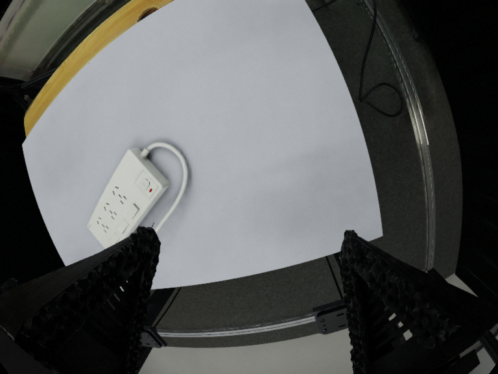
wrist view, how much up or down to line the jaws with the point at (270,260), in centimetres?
down 20.0
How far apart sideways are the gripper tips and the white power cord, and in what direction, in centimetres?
left 10.6
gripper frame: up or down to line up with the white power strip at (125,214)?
down
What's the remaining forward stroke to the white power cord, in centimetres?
18.2
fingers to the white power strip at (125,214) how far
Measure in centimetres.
30.5
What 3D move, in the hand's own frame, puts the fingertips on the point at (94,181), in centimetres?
left 31.2, then down 9.1, then forward 22.6
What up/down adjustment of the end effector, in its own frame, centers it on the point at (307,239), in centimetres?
down 15.9
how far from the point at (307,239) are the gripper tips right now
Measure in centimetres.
24.5
